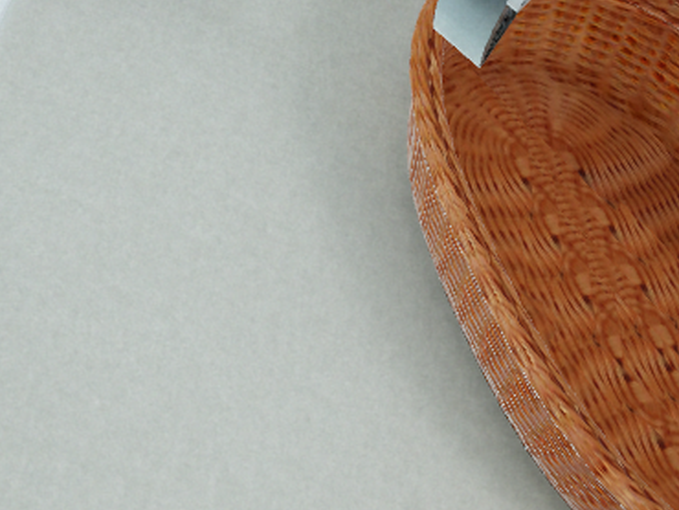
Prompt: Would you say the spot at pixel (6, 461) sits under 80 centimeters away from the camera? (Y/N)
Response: Y

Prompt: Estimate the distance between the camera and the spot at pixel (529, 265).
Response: 66 centimeters

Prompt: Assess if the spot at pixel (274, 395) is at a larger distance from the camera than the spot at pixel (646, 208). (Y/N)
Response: N

